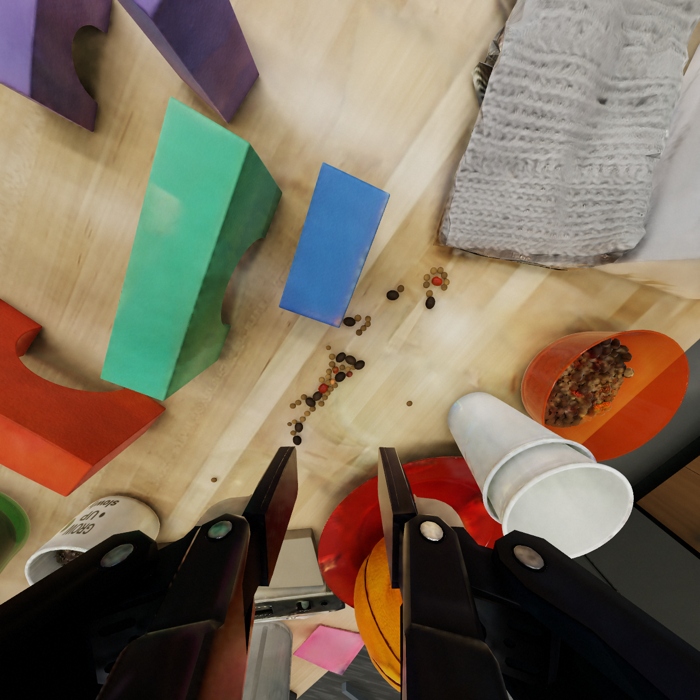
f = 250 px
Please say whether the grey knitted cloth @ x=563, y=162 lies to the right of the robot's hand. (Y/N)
Y.
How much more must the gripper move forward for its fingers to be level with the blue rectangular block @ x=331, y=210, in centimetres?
3.6 cm.
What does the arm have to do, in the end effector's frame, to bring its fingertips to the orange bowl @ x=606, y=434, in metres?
Right by 0.246 m, down by 0.046 m and forward by 0.125 m.
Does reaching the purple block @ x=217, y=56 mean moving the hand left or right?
Left.
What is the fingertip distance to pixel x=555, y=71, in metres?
0.249 m.
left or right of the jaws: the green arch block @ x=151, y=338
Left.
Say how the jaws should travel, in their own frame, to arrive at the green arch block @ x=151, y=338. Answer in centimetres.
Left by 10.7 cm, up by 5.0 cm and forward by 4.4 cm.
